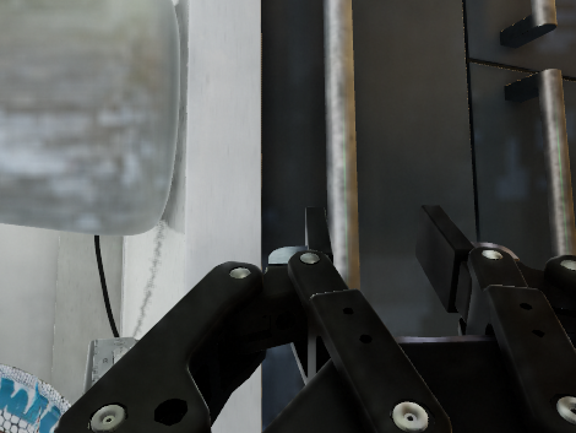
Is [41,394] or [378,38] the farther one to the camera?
[41,394]

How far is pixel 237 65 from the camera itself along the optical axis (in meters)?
0.223

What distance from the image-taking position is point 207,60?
0.217 metres

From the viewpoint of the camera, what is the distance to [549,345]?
8.3 centimetres

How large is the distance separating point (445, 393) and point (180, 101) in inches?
7.63

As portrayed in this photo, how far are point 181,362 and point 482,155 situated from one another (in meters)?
0.275

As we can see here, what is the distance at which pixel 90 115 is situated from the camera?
0.685ft

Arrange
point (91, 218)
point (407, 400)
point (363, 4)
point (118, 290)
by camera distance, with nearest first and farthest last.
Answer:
point (407, 400)
point (91, 218)
point (363, 4)
point (118, 290)

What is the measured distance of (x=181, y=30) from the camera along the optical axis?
236mm

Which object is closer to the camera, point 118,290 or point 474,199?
point 474,199

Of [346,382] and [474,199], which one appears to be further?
[474,199]

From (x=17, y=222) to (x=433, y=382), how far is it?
0.783 ft

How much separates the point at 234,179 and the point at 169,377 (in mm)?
142

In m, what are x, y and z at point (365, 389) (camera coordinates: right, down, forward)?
(0.013, 0.028, 0.075)

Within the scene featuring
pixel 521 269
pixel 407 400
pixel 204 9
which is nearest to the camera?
pixel 407 400

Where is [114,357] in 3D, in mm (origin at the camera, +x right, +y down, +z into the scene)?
(-105, 85, 285)

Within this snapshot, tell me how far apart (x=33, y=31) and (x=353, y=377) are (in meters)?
0.207

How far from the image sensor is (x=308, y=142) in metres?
0.259

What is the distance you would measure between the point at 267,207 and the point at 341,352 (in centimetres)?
16.7

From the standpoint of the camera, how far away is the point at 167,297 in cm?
25.7

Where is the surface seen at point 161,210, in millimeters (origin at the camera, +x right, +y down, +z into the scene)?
(-71, -4, 258)

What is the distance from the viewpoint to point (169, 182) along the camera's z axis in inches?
9.75

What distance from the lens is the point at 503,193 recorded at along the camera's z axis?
1.018 ft
